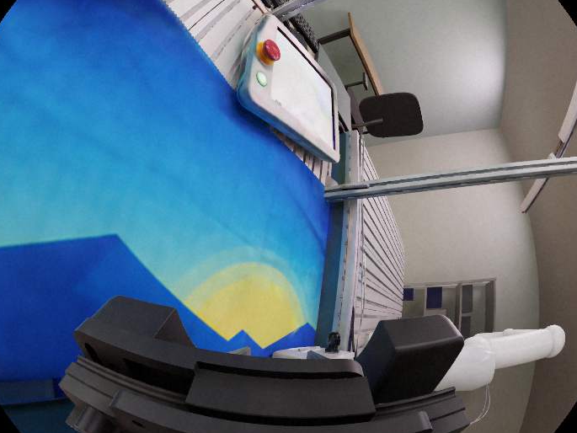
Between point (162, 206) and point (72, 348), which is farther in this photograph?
point (162, 206)

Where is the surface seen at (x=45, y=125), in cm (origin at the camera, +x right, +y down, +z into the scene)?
(-20.3, -7.5, 11.2)

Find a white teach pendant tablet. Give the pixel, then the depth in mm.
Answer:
(271,85), 333 mm

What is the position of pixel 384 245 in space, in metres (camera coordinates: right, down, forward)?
(0.356, 0.108, 0.830)

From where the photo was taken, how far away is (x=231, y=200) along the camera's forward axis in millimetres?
307

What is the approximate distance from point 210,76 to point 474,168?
0.516m

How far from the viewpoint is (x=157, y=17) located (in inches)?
7.22

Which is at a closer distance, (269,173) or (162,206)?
(162,206)

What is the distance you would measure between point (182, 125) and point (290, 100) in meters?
0.217

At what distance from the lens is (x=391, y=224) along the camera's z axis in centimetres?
102.4

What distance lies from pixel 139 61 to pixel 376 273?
0.754 m

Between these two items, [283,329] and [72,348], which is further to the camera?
[283,329]

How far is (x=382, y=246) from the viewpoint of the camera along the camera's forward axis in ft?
2.619

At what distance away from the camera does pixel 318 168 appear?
0.557 meters

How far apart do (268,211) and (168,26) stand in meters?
0.308

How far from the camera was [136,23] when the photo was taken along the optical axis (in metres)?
0.170

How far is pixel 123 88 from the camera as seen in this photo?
17.7cm

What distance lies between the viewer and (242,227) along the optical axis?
320 mm
